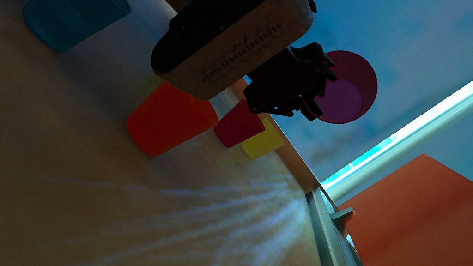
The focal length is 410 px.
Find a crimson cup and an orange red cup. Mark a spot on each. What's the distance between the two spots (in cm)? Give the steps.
Crimson cup: pixel (235, 121), depth ≈ 76.9 cm
Orange red cup: pixel (179, 120), depth ≈ 41.9 cm
Gap in the image plane ≈ 5.7 cm
Depth gap = 76.9 - 41.9 = 35.0 cm
Total distance = sqrt(gap in the image plane^2 + depth gap^2) = sqrt(5.7^2 + 35.0^2) = 35.5 cm
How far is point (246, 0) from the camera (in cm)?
21.8
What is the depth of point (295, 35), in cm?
23.6
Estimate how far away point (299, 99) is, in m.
0.412
